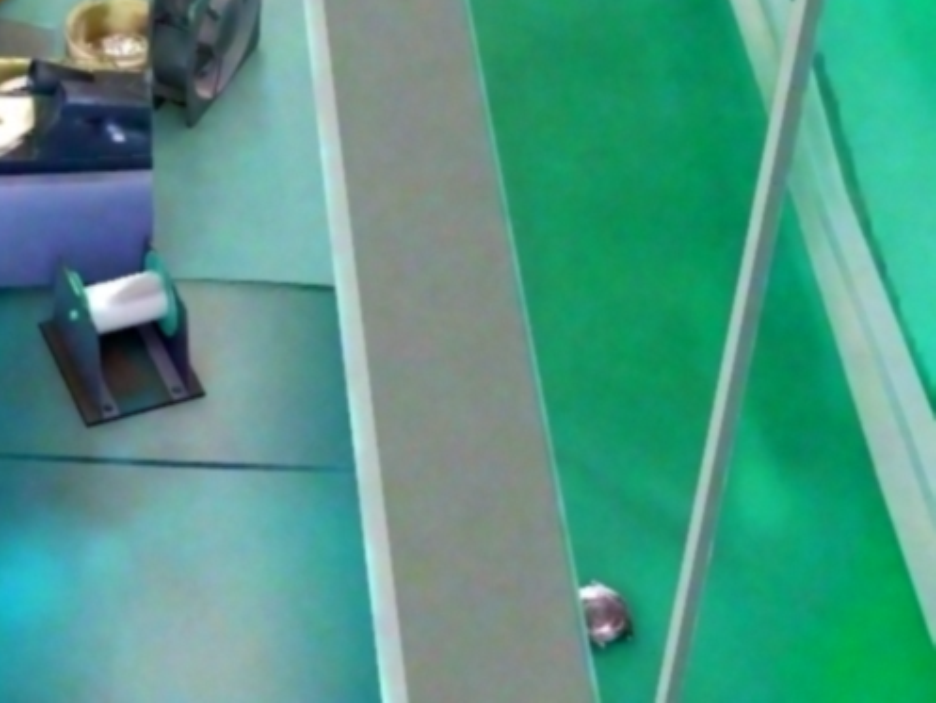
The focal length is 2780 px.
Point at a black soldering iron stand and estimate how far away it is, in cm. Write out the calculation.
Position in the image: (115, 132)
Opposite edges: (53, 62), (53, 173)
Apparent size = 173 - 62 = 111 px
Actual size ≈ 8.4 cm
Depth = focal length × actual size / apparent size = 2780 × 8.4 / 111 = 210.4 cm
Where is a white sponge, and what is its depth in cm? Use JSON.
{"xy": [10, 123], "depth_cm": 207.7}
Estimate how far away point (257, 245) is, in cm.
214.3
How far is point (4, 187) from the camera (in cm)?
205.0
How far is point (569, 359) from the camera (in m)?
2.06
